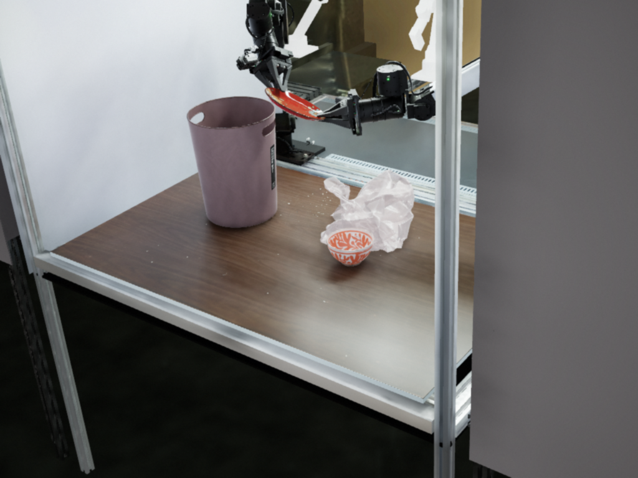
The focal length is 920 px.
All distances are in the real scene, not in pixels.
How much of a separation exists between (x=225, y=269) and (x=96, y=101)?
0.611 m

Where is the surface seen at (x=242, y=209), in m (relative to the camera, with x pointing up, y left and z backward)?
(0.076, 0.196, -2.370)

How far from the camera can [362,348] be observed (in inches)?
74.93

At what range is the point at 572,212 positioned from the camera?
1.346 metres

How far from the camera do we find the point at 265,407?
2.946m

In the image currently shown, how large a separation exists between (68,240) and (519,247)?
144.4 centimetres

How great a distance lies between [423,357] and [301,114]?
0.647 metres

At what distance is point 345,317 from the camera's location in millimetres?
2010

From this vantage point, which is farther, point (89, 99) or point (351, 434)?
point (351, 434)

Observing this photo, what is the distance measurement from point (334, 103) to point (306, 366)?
4.834 ft

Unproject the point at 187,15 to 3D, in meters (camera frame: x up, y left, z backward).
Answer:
(0.638, 0.375, -2.629)

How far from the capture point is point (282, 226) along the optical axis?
94.29 inches

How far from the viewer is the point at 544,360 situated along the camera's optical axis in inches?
58.79

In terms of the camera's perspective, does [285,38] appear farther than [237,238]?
Yes

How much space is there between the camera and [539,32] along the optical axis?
49.50 inches

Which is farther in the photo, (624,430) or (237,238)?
(237,238)

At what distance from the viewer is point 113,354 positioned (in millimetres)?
3254

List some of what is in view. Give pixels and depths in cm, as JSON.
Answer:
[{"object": "plastic bag", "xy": [385, 195], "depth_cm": 229.8}, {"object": "red plate", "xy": [303, 109], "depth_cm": 224.1}, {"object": "trash bin", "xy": [227, 156], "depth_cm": 228.9}]
